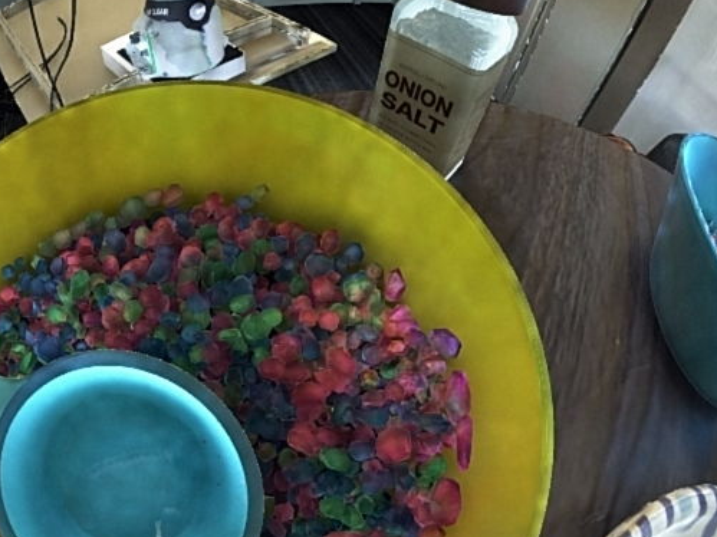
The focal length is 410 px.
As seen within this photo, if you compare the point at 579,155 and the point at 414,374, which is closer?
the point at 414,374

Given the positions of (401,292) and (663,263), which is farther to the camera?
(663,263)

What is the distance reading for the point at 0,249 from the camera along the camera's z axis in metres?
0.097

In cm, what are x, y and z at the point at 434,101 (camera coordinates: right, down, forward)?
(3.0, -6.4, 14.7)

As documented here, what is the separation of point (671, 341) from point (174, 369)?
8.10 inches

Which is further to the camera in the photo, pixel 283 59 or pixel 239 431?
pixel 283 59

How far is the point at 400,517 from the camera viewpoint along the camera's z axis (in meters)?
0.085

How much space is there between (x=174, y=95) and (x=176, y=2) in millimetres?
556

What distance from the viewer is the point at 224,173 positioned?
128mm

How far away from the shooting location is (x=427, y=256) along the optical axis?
0.108 m

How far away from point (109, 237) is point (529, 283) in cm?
16.9

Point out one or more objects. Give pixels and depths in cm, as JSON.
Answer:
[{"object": "utensil", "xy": [98, 480], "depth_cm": 8.5}]

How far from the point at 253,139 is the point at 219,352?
0.066m

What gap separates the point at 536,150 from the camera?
23.0cm

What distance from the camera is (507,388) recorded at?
0.275 feet

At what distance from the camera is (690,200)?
127mm

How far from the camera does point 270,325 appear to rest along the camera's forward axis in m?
0.108

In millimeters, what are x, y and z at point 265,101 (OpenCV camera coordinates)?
(-28, -51, 115)
